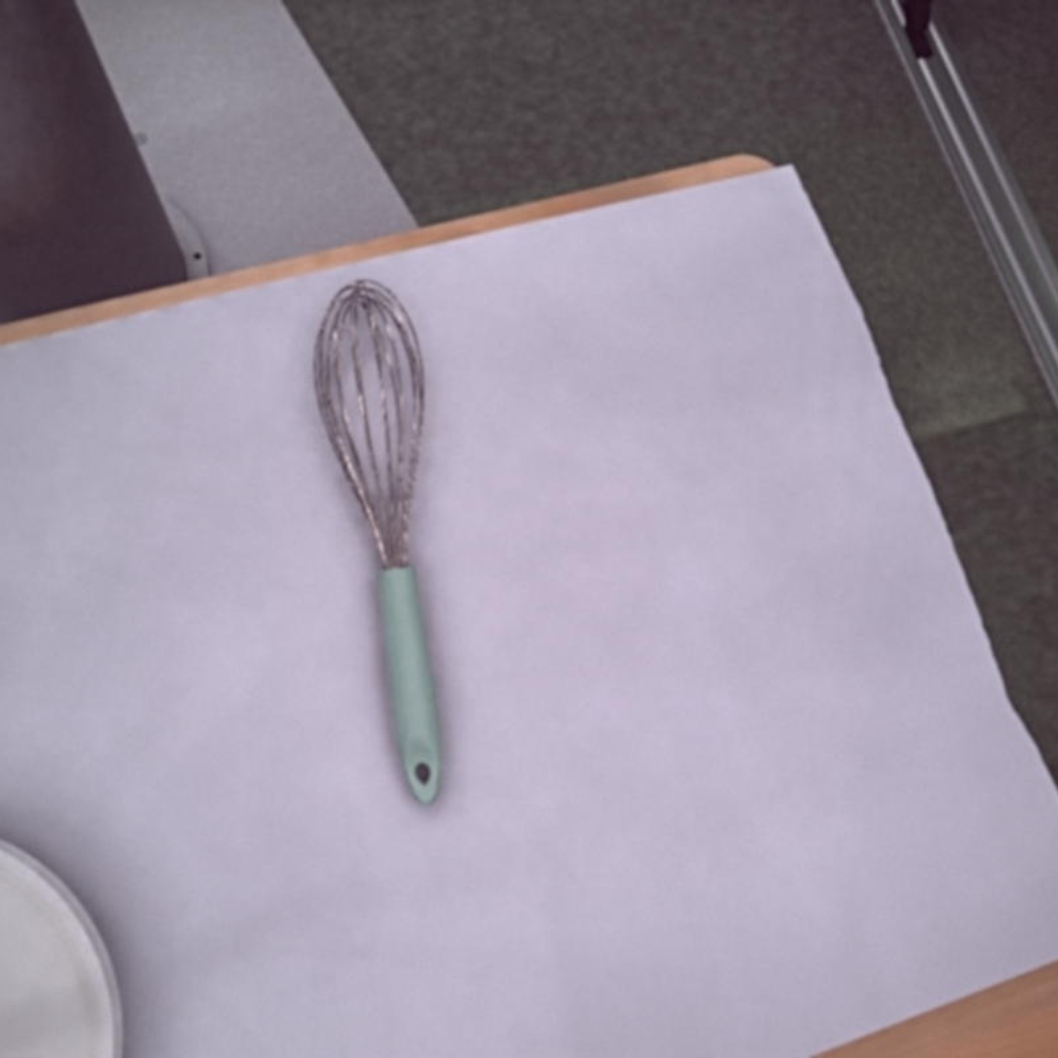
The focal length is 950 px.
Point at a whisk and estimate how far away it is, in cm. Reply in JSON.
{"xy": [413, 728], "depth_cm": 49.9}
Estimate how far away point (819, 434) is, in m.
0.58
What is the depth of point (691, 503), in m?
0.57
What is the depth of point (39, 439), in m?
0.54
